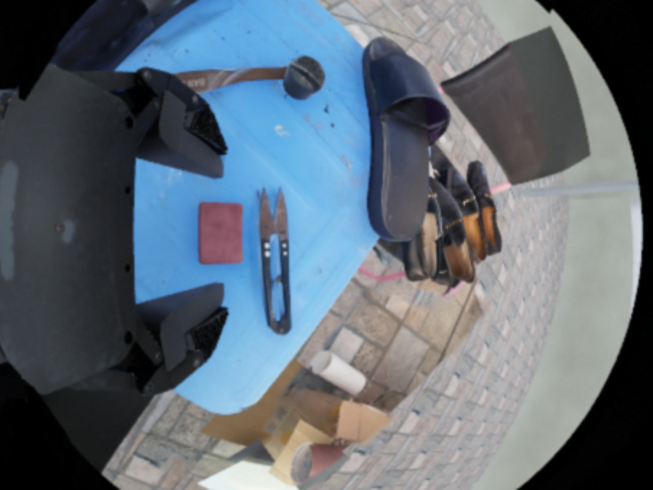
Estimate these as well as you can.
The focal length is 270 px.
### What's the depth to the folding chair seen at (535, 114)? (in cm)
48.4cm

### What's the z-distance of the black slide sandal seen at (426, 116) from the camera? (in cm)
33.3cm

### Give the 3D distance separating the maroon sanding block seen at (218, 246) and the folding chair seen at (535, 114). (in cm)
75.2cm

### the depth at the maroon sanding block seen at (218, 246)? (in cm)
21.1cm

### Give me the range from the camera to the thread snips seen at (273, 229). (in cm)
24.3cm

### What is the true 3D distance from the thread snips seen at (273, 229) to the black loafer seen at (477, 185)? (in cm)
68.0cm

### depth of the black loafer seen at (477, 185)
(in cm)
69.0cm

### I want the depth gap: how far behind point (113, 221) is point (432, 125)? (in cm)
26.3cm

